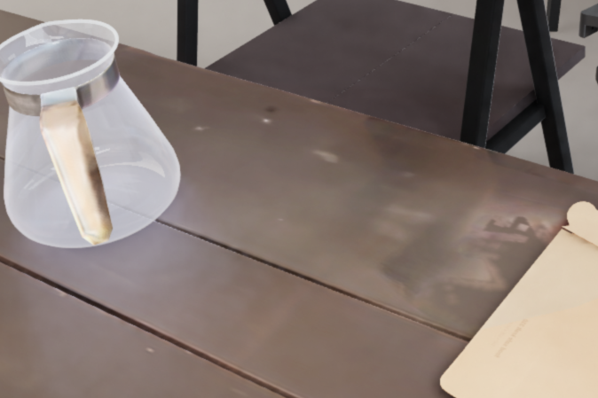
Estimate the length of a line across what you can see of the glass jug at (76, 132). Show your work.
Physical size ≈ 9.5 cm
Edge pixels: (6, 142), (155, 123)
Size in pixels = √((155 - 6)² + (142 - 123)²) = 150 px
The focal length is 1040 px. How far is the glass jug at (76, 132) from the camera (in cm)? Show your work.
Distance from the camera = focal length · physical size / size in pixels = 1040 · 9.5 / 150 = 65.9 cm
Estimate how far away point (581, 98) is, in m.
2.06
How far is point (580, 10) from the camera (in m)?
2.38
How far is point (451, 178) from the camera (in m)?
0.72
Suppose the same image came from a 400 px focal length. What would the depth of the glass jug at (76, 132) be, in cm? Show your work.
Distance from the camera = focal length · physical size / size in pixels = 400 · 9.5 / 150 = 25.3 cm
